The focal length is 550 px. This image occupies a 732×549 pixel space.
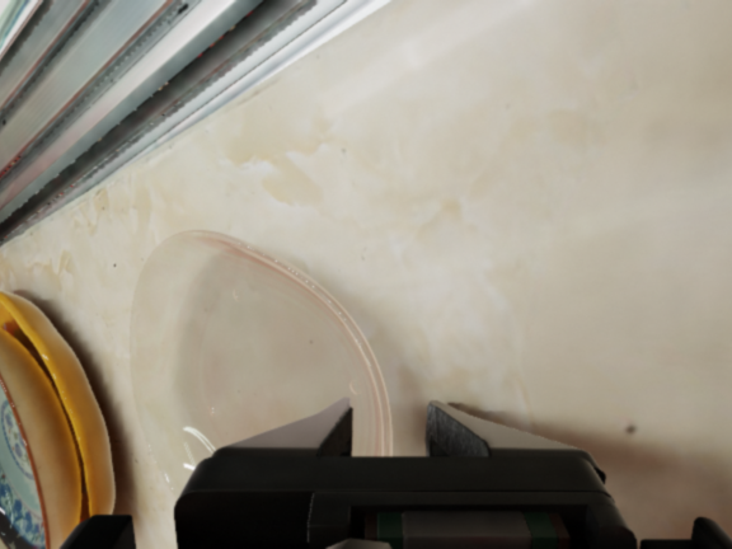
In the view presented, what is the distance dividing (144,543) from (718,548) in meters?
0.335

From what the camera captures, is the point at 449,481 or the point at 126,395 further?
the point at 126,395

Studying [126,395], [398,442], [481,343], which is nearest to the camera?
[481,343]

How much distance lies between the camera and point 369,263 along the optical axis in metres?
0.183

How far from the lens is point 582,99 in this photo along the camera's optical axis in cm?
13.3

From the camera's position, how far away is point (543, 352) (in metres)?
0.152

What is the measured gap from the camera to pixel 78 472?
314 millimetres

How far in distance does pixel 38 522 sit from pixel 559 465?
1.248 ft

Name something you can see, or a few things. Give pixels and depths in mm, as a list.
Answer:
- cream plate (61, 510): 295 mm

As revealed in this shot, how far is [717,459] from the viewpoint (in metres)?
0.130

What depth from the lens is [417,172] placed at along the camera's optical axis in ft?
0.541

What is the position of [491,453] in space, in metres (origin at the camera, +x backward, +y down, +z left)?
(-0.097, 0.032, -0.022)

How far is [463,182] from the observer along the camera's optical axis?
6.16 inches

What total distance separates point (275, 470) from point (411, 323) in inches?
3.63

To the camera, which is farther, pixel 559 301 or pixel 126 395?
pixel 126 395

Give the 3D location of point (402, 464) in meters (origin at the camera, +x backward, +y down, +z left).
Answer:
(-0.093, 0.032, -0.006)

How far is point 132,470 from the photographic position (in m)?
0.319

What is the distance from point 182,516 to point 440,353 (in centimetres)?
10.1
